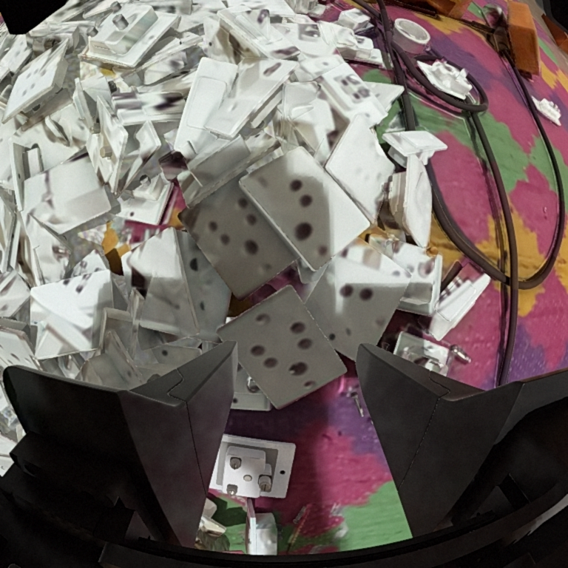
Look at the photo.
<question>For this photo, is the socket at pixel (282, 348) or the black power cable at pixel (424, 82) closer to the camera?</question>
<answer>the socket</answer>
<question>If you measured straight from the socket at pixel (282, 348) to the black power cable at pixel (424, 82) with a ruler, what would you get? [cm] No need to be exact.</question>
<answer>23 cm</answer>
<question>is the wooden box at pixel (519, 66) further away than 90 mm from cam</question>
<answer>yes</answer>
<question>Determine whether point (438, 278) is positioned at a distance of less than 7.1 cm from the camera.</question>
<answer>no</answer>
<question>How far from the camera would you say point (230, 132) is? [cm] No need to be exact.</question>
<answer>12 cm</answer>
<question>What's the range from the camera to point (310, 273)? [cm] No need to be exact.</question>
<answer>16 cm</answer>
